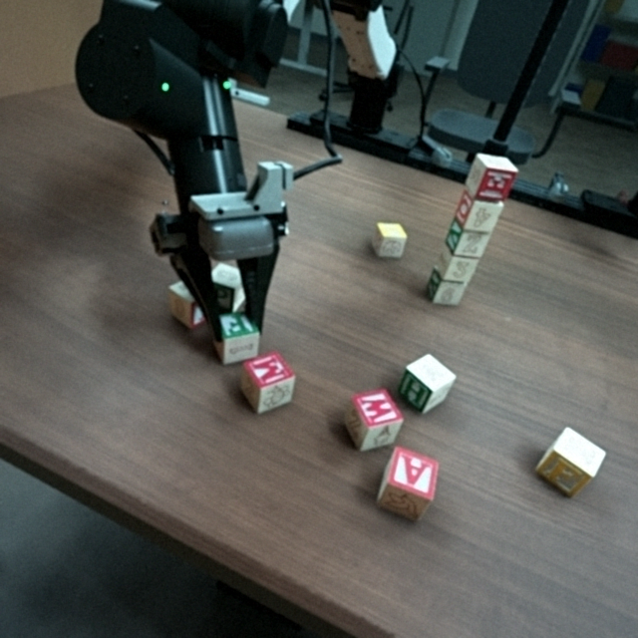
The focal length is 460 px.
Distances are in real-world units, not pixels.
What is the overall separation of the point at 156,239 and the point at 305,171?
0.456ft

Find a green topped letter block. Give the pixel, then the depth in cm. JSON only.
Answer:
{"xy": [239, 335], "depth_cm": 37.2}

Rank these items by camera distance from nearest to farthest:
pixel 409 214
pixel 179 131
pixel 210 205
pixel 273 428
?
pixel 210 205
pixel 179 131
pixel 273 428
pixel 409 214

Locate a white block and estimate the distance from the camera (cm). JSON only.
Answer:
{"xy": [566, 456], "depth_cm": 33.3}

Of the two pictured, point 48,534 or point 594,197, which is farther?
point 48,534

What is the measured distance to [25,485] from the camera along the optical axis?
3.319 feet

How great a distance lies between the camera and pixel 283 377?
0.347m

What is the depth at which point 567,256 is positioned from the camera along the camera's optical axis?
0.657 metres

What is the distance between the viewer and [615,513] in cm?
34.1

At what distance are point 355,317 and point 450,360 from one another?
0.102m

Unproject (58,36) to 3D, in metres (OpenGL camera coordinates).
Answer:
(-0.460, 0.499, -0.806)

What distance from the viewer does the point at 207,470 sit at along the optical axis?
312 mm

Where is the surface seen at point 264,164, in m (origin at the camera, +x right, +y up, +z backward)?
(-0.035, 0.100, -0.298)

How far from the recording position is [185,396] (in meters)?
0.356

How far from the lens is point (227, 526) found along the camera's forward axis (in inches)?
11.24

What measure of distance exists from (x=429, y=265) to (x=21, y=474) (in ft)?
3.342

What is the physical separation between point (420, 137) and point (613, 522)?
70.6 cm

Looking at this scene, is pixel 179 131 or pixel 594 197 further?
pixel 594 197

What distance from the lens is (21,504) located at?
98.0cm

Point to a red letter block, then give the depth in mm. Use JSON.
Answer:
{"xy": [384, 422], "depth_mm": 331}
